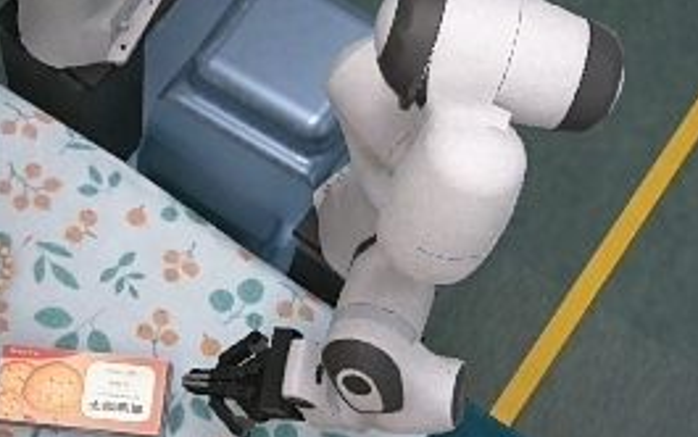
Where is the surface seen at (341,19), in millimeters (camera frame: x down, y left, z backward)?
(-278, 11, -1881)

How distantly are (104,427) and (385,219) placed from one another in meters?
0.58

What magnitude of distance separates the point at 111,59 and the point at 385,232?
0.73 meters

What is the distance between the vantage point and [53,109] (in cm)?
194.5

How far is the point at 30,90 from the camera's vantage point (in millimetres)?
1943

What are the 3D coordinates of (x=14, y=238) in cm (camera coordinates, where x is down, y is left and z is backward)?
(2.5, 42.6, -173.8)

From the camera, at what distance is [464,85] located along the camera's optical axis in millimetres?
1129

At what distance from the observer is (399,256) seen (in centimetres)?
121.7

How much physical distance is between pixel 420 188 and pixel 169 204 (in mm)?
700

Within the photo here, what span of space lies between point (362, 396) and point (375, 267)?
0.443 feet

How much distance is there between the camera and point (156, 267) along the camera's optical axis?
5.750 ft

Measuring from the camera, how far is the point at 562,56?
44.29 inches

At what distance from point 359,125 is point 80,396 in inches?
19.16

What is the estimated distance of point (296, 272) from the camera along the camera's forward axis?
1875mm

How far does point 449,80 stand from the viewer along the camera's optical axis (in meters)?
1.13

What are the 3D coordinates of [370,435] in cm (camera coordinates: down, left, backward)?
(27.2, -2.7, -171.9)

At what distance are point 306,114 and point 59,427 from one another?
1.702ft

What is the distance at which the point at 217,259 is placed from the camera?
176.8 cm
